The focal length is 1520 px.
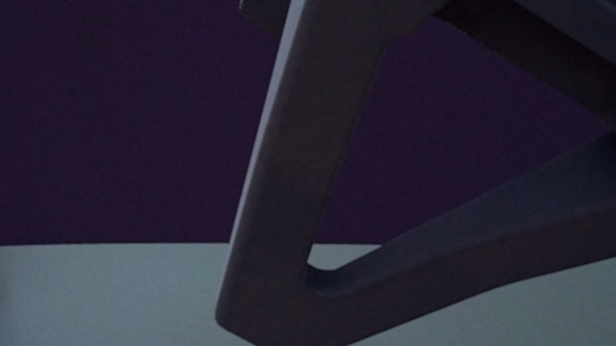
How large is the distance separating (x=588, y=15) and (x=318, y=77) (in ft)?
0.105

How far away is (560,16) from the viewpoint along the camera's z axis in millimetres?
159

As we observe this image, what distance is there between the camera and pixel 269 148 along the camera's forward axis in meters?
0.185

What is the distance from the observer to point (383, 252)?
202mm

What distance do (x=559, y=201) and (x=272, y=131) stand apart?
0.036 metres

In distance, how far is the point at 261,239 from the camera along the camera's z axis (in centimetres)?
19.6

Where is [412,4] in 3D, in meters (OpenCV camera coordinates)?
(0.011, -0.018, 0.162)

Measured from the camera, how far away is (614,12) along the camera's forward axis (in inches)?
6.26

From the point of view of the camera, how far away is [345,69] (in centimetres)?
17.2

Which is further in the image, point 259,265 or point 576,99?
point 259,265

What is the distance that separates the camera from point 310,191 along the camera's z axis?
18.9 cm

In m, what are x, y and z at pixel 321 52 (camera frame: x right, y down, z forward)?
(0.002, -0.013, 0.170)

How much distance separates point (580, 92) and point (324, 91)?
2.9 centimetres

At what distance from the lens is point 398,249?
7.89 inches

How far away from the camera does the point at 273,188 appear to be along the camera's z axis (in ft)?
0.623

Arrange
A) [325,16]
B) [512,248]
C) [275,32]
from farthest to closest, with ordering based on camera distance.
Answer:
[275,32] → [512,248] → [325,16]

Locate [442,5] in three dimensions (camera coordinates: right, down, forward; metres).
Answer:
(0.014, -0.018, 0.161)

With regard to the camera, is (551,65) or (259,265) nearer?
(551,65)

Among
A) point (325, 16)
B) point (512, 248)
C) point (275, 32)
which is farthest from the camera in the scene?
point (275, 32)

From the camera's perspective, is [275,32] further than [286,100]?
Yes
